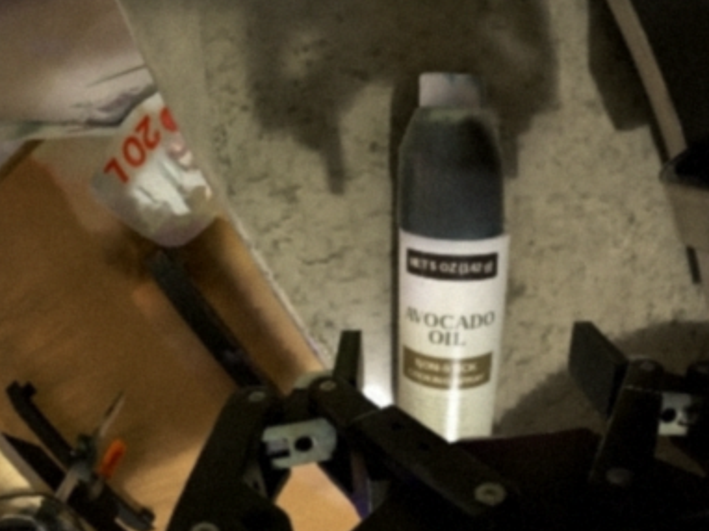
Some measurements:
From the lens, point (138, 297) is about 1134 mm away.
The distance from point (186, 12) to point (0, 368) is 1591 mm.
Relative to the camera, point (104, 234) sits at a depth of 1084 mm.
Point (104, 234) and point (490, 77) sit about 1151 mm from each other.
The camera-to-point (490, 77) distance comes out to 207 mm.
